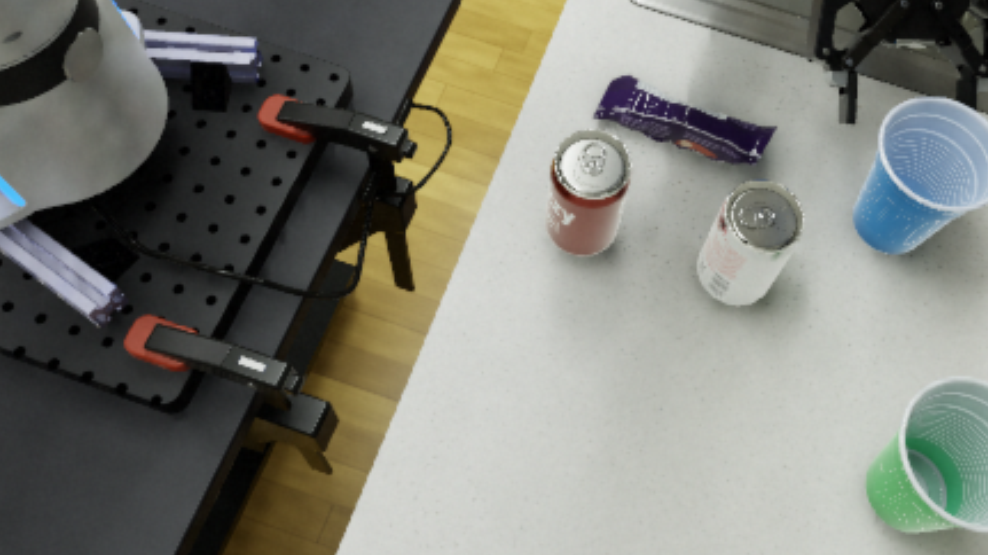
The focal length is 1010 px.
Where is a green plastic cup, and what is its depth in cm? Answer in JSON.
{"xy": [968, 485], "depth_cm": 66.8}
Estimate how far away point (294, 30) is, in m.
0.862
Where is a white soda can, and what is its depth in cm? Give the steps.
Location: (750, 228)
Edges: (713, 223), (786, 260)
Apparent size = √((786 − 713)² + (260 − 223)²) = 82 px
True size ≈ 5.5 cm
Distance from the camera = focal length × true size ÷ apparent size = 1010 × 5.5 ÷ 82 = 67.7 cm
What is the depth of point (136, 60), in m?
0.705
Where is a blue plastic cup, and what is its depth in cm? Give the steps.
Location: (924, 152)
Edges: (887, 115), (949, 220)
Apparent size = √((949 − 887)² + (220 − 115)²) = 122 px
True size ≈ 8.4 cm
Distance from the camera = focal length × true size ÷ apparent size = 1010 × 8.4 ÷ 122 = 69.5 cm
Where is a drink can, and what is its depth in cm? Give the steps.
Location: (597, 157)
Edges: (550, 183), (625, 202)
Apparent size = √((625 − 550)² + (202 − 183)²) = 77 px
True size ≈ 5.3 cm
Distance from the camera = focal length × true size ÷ apparent size = 1010 × 5.3 ÷ 77 = 69.5 cm
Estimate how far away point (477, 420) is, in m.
0.694
